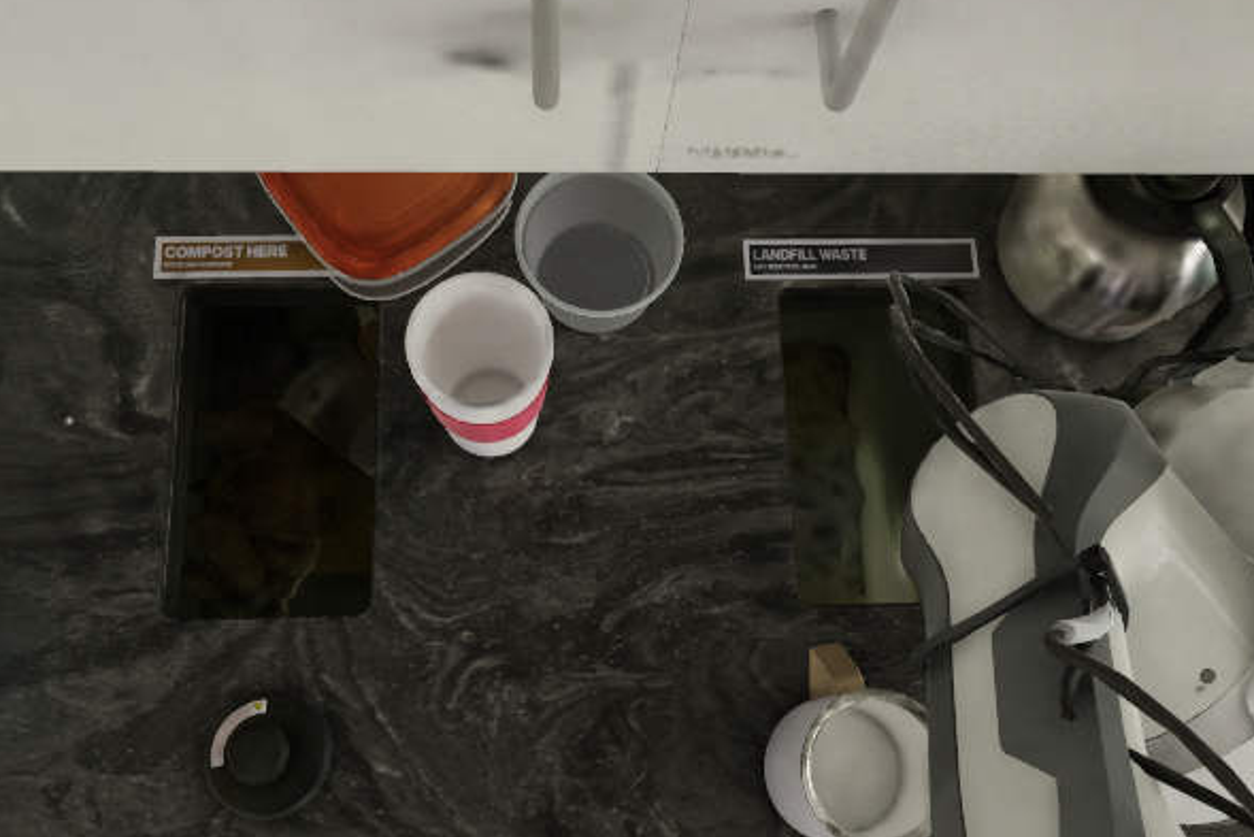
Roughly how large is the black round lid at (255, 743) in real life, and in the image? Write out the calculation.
True size: about 8.1 cm
Edge pixels: (223, 711), (310, 798)
Apparent size = sqrt((310 - 223)^2 + (798 - 711)^2) = 123 px
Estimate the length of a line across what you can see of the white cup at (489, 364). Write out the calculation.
True size: about 8.5 cm
Edge pixels: (408, 364), (551, 364)
Apparent size = 551 - 408 = 143 px
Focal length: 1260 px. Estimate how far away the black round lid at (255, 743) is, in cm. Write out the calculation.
Depth = focal length * true size / apparent size = 1260 * 8.1 / 123 = 83.0 cm
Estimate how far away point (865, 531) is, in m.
1.549
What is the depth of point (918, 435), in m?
1.343
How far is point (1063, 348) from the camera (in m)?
0.958
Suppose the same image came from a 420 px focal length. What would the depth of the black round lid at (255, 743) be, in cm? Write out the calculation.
Depth = focal length * true size / apparent size = 420 * 8.1 / 123 = 27.7 cm
